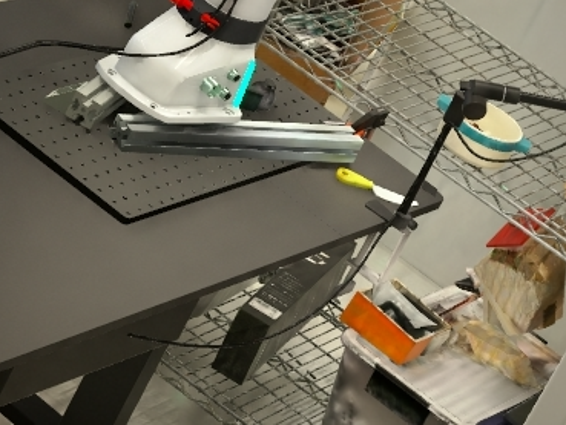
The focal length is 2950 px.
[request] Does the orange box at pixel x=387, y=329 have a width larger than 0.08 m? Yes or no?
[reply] Yes
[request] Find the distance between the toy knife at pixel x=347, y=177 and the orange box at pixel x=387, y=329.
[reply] 0.65 m
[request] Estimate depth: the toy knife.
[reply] 4.17 m
